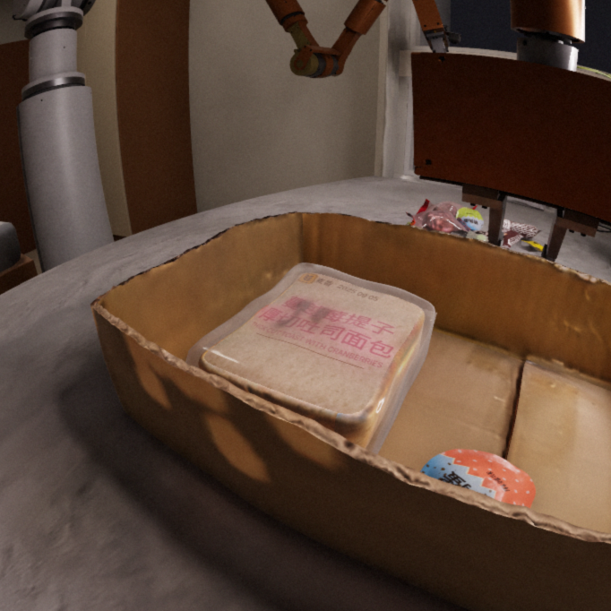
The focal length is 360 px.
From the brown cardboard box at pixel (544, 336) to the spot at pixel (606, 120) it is 13.5 cm.
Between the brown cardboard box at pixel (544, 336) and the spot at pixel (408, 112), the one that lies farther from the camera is the spot at pixel (408, 112).
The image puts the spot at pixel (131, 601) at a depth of 8.0 cm.
